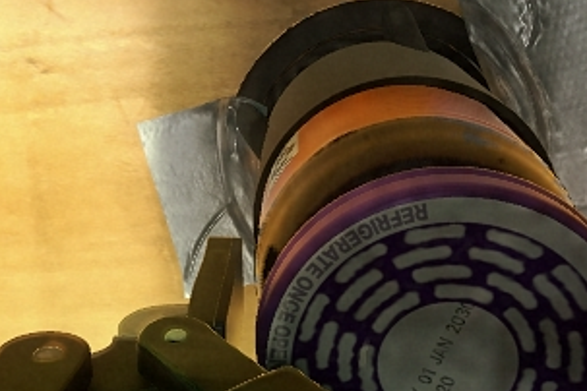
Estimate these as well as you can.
Q1. Is the spot at <276, 47> on the left or right of the gripper as seen in the photo?
A1. left

Q2. Along the gripper's forward direction, how far do the fingertips have left to the spot at <276, 47>? Write numbers in words.
A2. eighty-six millimetres

Q3. up/down in my cam frame to face the spot at <276, 47>
A3. up

